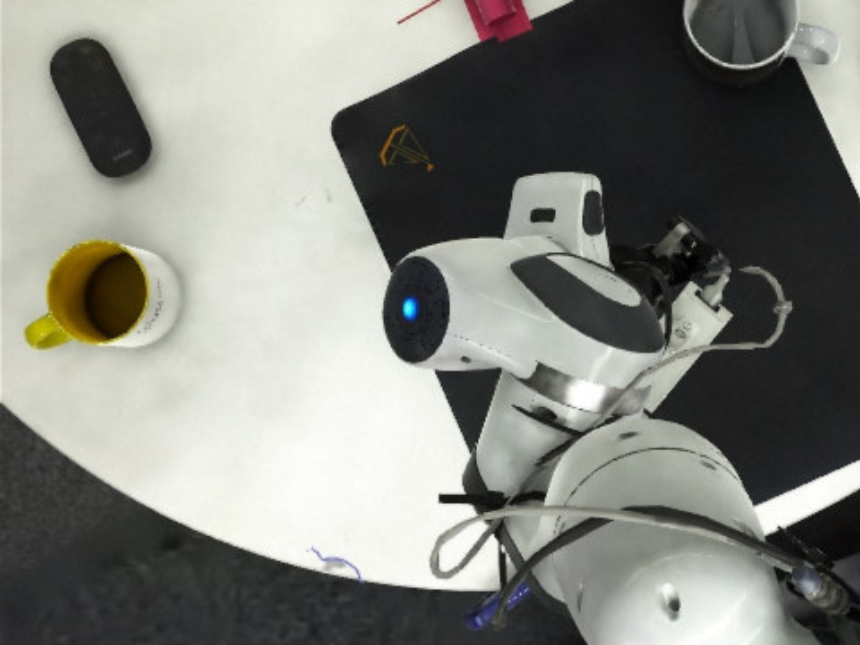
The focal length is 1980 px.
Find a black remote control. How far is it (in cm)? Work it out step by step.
Location: (86, 70)
Edges: (68, 43), (132, 171)
Span in the image = √((132 − 68)² + (171 − 43)²) = 143 px
Physical span ≈ 12.0 cm
Depth = focal length × physical span / span in the image = 1980 × 12.0 / 143 = 166.2 cm
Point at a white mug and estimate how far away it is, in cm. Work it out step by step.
Location: (111, 296)
Edges: (99, 240), (103, 345)
Span in the image = √((103 − 99)² + (345 − 240)²) = 105 px
Physical span ≈ 8.6 cm
Depth = focal length × physical span / span in the image = 1980 × 8.6 / 105 = 162.2 cm
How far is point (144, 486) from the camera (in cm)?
162.7
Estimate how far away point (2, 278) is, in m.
1.641
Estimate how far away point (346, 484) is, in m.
1.616
